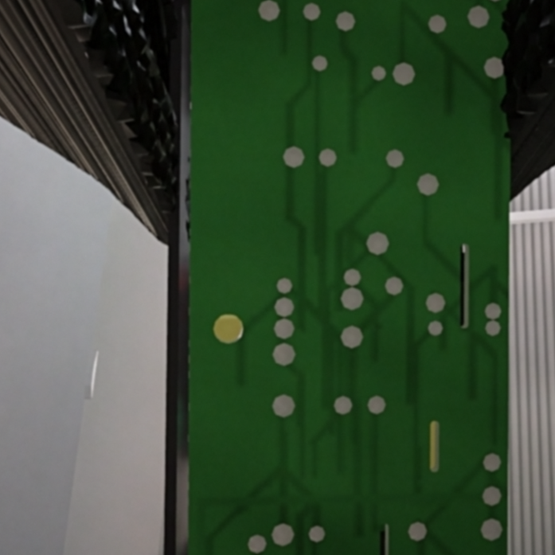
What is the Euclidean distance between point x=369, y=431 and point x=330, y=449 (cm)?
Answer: 0.5
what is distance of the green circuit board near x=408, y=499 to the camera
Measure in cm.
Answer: 9.9
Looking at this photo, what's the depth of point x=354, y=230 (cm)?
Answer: 9.7
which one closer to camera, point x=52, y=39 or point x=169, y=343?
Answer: point x=52, y=39
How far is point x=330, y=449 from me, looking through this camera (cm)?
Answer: 9.8
